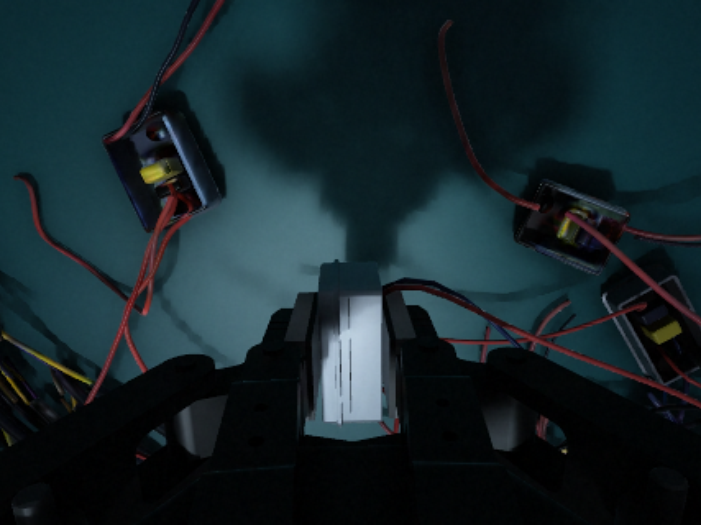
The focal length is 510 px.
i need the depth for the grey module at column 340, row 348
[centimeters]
14.7 centimeters

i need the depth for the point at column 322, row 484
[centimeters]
7.6 centimeters

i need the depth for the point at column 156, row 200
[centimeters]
20.8 centimeters

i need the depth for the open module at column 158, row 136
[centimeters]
19.5 centimeters

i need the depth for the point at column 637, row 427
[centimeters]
8.6 centimeters

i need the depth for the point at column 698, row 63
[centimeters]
20.0 centimeters

